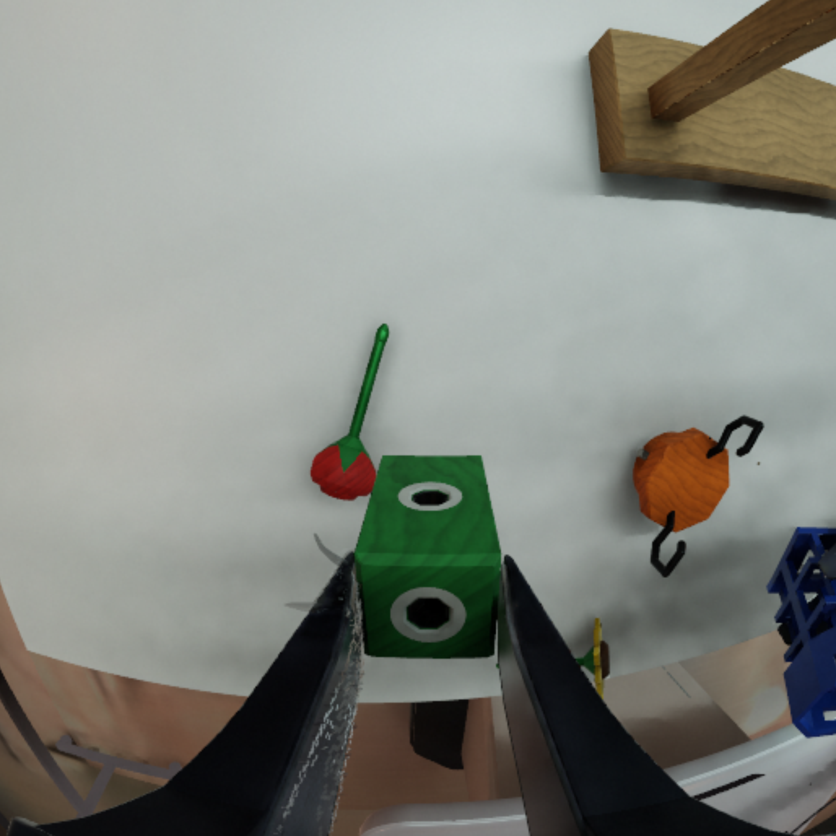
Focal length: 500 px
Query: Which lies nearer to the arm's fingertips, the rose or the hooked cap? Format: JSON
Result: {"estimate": "rose"}
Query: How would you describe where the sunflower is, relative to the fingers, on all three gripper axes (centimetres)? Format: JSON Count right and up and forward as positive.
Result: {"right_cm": 8.9, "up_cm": -17.4, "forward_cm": 4.9}
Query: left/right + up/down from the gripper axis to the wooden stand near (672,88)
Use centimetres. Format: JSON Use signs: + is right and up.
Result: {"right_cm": 10.4, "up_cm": 9.8}
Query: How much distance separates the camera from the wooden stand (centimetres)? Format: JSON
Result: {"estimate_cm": 18.3}
